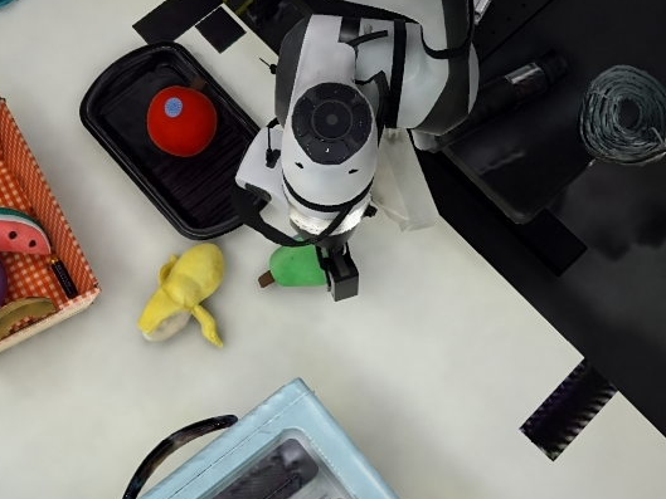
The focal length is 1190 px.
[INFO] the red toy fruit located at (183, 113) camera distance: 4.4 feet
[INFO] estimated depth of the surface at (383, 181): 3.9 feet
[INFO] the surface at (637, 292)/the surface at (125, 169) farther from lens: the surface at (637, 292)
